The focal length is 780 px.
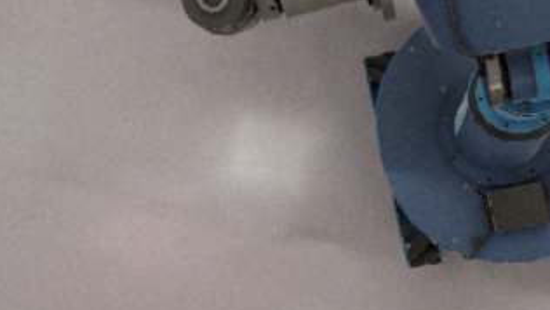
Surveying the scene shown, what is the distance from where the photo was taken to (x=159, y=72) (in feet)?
7.161

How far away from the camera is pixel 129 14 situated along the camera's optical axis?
2221 mm

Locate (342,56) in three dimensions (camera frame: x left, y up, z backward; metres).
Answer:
(-0.176, 0.262, -2.085)

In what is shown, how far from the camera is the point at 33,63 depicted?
2.264 meters

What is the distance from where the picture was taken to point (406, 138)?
5.740 feet

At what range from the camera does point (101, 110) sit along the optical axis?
7.231 ft

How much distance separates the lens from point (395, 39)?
2.063m

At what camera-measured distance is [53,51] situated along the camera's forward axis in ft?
7.403

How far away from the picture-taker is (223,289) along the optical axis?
2.075m

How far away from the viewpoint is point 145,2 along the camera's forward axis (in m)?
2.216

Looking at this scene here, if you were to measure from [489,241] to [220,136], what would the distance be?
0.782m

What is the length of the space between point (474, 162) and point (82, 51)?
1.169m

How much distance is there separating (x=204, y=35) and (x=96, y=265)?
0.714 meters

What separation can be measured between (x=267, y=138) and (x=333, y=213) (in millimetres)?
268

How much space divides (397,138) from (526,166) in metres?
0.273

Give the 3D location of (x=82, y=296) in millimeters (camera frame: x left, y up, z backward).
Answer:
(543, -400, -2151)

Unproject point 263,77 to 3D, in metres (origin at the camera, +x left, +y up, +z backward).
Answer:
(0.033, 0.211, -2.121)
